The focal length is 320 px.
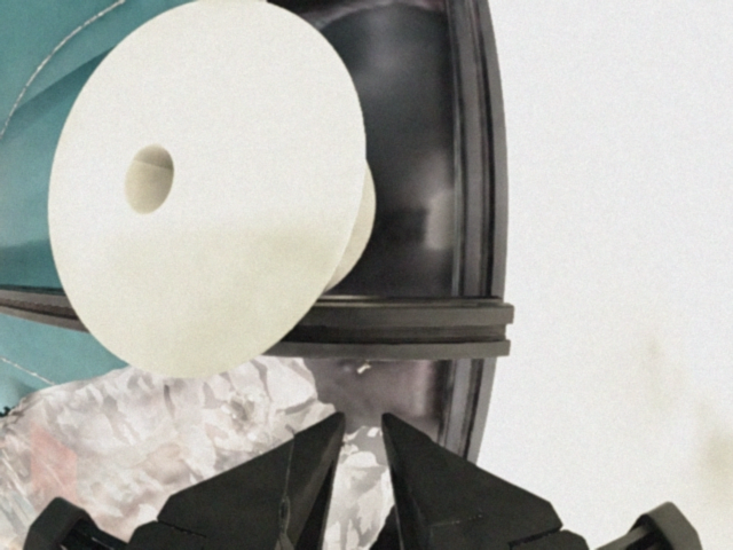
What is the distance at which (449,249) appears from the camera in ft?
0.48

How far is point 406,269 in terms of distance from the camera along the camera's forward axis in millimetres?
147

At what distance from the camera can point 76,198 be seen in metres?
0.06

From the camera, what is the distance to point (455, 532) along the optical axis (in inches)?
1.60

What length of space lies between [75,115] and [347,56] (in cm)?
12.6

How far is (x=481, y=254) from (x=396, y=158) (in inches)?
2.31

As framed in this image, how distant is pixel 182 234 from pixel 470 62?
0.13m

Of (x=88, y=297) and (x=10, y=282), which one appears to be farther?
(x=10, y=282)

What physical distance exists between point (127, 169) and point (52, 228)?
0.135 feet

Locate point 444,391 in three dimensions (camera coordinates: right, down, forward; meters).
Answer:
(0.039, 0.058, 0.149)

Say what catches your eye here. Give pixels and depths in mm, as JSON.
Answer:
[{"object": "white wire spool", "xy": [210, 172], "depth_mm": 59}]

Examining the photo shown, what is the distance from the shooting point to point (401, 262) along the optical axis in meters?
0.15

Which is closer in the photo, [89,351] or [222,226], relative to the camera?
[222,226]

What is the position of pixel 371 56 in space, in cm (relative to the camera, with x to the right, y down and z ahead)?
(0.3, -11.0, 13.4)

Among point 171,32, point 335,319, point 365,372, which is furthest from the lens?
point 365,372

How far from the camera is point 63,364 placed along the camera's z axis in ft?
0.54

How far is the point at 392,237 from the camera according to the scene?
0.15 meters

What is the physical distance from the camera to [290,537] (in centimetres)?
4.5
